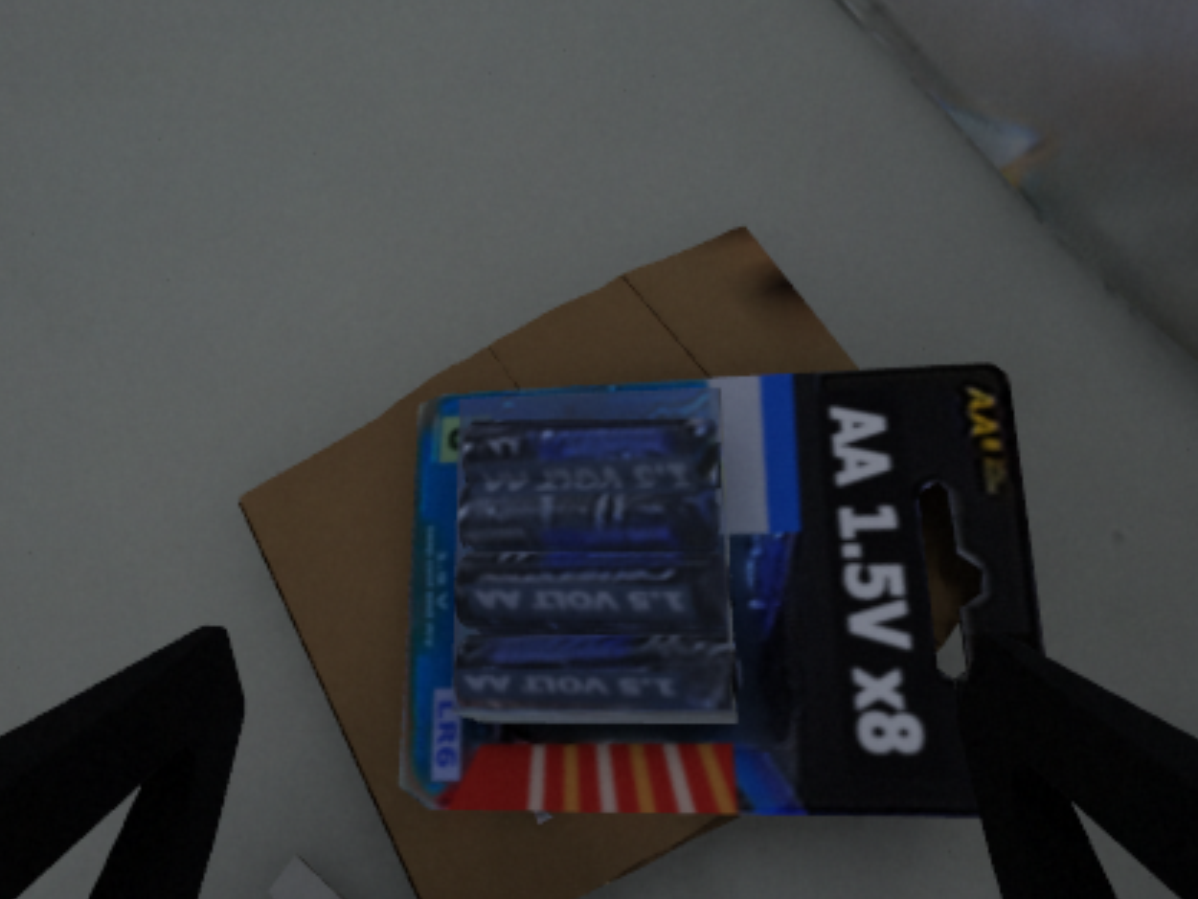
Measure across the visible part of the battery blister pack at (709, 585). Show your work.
Actual span ≈ 12.6 cm
Opposite edges: (408, 581), (1036, 591)
Span in the image = √((1036 - 408)² + (591 - 581)²) = 628 px
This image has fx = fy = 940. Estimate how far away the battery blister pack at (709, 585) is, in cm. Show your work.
Depth = focal length × actual span / span in the image = 940 × 12.6 / 628 = 18.9 cm
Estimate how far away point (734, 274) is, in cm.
22.9
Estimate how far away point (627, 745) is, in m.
0.19
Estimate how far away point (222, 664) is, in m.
0.11
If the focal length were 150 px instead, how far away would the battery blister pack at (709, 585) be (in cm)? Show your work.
Depth = focal length × actual span / span in the image = 150 × 12.6 / 628 = 3.0 cm
